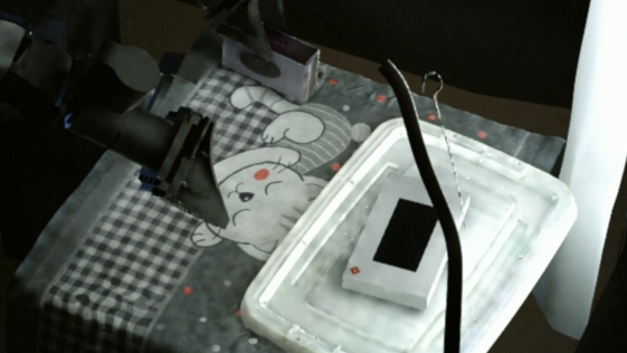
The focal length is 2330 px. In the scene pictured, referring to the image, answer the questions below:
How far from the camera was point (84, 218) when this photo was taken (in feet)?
9.033

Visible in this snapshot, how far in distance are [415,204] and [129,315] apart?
14.15 inches

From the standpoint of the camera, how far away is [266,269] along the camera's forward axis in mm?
2678

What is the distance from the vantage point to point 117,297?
8.748 feet

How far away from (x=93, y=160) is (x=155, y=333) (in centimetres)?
65.0

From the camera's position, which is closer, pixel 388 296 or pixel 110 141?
pixel 110 141

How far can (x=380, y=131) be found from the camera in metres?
2.832

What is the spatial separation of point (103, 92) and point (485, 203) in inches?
21.66

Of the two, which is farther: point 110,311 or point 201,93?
point 201,93

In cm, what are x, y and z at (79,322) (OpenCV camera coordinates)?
(-26.7, 16.7, 266.2)

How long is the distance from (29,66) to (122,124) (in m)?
0.116

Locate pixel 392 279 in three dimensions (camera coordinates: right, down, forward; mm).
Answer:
(90, 117, 2642)

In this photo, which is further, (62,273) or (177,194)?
(62,273)

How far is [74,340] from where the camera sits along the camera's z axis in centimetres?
267.8

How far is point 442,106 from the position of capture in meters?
2.888

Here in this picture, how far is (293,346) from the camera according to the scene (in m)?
2.610

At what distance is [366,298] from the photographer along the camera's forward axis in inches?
104.63
